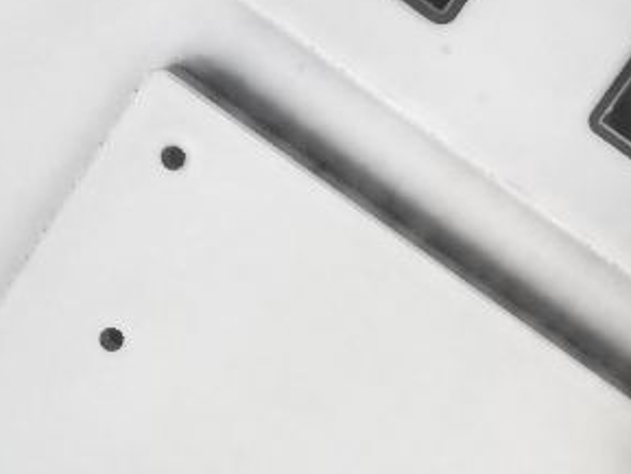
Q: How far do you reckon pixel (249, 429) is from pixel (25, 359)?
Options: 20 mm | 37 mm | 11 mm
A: 37 mm
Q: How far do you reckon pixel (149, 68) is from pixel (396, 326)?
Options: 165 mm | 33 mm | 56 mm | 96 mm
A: 56 mm
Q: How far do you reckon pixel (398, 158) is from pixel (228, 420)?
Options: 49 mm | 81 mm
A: 49 mm
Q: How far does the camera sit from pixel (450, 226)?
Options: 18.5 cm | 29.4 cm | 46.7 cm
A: 18.5 cm
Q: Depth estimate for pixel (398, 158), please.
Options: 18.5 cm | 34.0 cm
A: 18.5 cm
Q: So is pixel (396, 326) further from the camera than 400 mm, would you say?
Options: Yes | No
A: No
